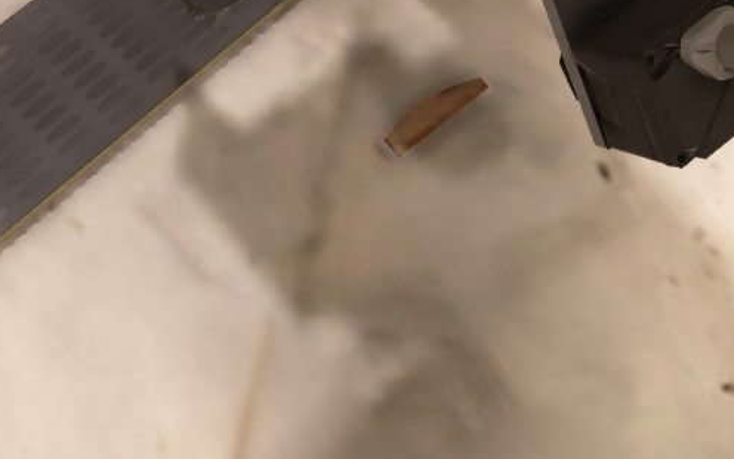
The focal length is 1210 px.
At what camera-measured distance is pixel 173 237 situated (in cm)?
33.2

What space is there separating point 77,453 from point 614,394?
0.143 meters

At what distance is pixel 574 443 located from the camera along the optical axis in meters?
0.324

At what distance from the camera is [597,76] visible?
8.64 inches

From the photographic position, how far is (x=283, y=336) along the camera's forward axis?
1.068 ft

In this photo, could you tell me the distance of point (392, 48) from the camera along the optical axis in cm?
36.1

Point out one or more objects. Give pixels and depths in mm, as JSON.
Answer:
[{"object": "wood shaving", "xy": [446, 108], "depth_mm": 354}]

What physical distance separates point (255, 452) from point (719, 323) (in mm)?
134

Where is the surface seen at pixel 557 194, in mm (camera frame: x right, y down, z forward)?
(55, -10, 350)

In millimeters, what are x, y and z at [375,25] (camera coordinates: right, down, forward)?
(2, -62, 364)

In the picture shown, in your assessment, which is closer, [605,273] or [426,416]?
[426,416]

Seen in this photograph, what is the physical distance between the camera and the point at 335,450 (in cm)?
31.6

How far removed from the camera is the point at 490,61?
1.193ft

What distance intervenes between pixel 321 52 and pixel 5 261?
0.109m

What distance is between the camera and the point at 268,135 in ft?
1.136

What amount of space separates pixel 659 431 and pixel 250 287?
0.382 ft
